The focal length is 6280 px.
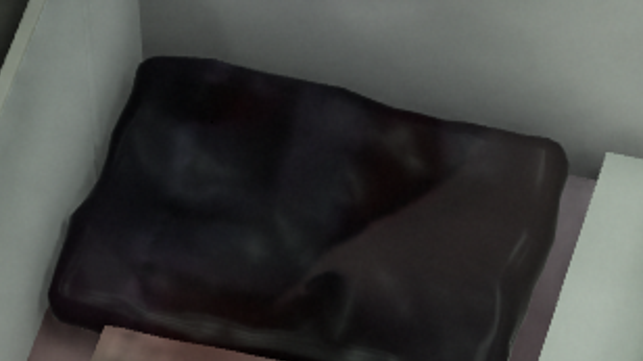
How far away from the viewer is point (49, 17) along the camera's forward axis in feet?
2.171

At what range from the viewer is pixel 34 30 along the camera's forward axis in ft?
2.155

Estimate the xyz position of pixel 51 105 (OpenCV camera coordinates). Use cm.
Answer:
(-2.9, -0.8, 67.2)

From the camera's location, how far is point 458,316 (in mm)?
677

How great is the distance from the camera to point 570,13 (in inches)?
26.78

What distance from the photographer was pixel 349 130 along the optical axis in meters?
0.692

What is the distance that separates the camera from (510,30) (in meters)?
0.686

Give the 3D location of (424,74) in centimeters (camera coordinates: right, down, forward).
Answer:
(1.1, -1.2, 69.7)

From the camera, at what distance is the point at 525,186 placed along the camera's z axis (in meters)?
0.688

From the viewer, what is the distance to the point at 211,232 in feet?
2.244

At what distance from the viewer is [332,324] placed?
677 millimetres

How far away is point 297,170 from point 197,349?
26mm

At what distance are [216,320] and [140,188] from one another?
0.020 m

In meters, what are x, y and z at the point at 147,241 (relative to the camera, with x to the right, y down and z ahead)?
(-0.019, 0.007, 0.684)
